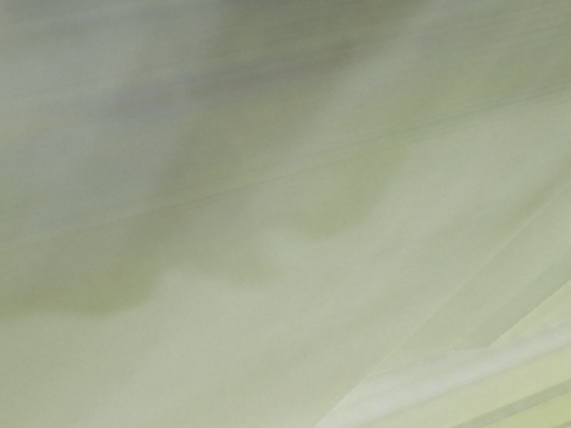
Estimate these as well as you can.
Operator: Determine whether point [97, 23] is positioned at a distance of less than 4 centimetres from the camera.
Robot: no
Operator: Looking at this photo, is point [484, 426] farther from the camera than point [220, 331]?
Robot: yes
Operator: What's the camera's distance to point [404, 52]? In centimetres, please. Roughly is fine.
Robot: Point [404, 52] sits about 12 centimetres away.
Operator: Estimate the camera's range to point [184, 0]. In centimetres, please. Roughly is fine.
Robot: Point [184, 0] sits about 9 centimetres away.
Operator: Let me know the depth of point [149, 347]. In centimetres, please. Roughly is fine.
Robot: It's roughly 18 centimetres from the lens.
Operator: How far away does point [254, 291] sit from the point where this was shot? In centimetres, please. Roughly is fine.
Robot: 17 centimetres or so.
Operator: Estimate the real-world distance between point [184, 0] and point [220, 331]. In centimetres, please. Roughly is fine.
Robot: I get 10 centimetres.
